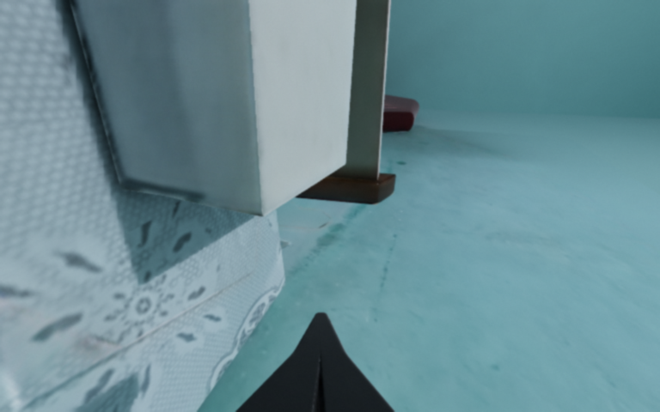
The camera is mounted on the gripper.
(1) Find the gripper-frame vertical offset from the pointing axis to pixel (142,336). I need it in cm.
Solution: down by 6
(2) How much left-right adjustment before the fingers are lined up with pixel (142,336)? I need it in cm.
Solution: left by 12
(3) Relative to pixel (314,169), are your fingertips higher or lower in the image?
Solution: Lower
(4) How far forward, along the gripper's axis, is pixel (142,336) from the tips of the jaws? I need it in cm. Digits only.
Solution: 5
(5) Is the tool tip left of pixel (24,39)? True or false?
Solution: False
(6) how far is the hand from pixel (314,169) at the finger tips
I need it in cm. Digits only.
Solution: 9
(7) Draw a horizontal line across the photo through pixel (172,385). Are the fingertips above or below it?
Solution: Above
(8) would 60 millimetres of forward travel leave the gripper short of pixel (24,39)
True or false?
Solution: False
